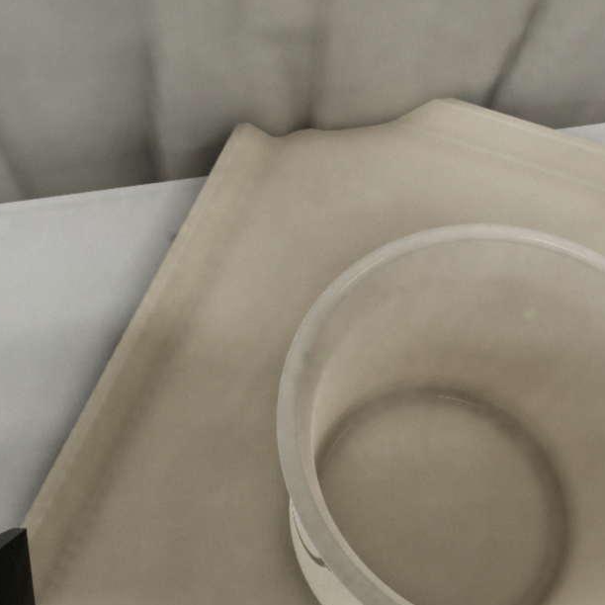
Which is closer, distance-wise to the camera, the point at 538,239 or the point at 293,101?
the point at 538,239

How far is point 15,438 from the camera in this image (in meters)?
0.197

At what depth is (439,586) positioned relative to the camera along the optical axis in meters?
0.174

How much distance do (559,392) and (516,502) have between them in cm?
3.3

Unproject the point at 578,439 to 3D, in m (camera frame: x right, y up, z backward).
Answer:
(0.065, -0.032, -0.173)

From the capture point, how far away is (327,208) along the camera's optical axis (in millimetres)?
233

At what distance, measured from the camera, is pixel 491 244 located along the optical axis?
0.474 ft

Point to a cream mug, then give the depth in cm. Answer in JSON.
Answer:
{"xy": [453, 382], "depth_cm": 19.4}

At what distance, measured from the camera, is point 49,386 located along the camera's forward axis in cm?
20.4

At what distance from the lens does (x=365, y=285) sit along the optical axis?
0.140 metres

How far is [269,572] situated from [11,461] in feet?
0.238

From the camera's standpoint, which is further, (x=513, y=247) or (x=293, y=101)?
(x=293, y=101)

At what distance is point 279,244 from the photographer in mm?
226

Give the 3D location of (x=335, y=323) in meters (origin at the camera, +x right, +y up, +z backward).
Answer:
(0.006, -0.004, -0.137)

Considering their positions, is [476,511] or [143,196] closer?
[476,511]

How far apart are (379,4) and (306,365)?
0.121 meters

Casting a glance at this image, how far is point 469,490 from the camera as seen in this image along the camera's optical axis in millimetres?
186

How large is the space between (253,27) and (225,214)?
5.3cm
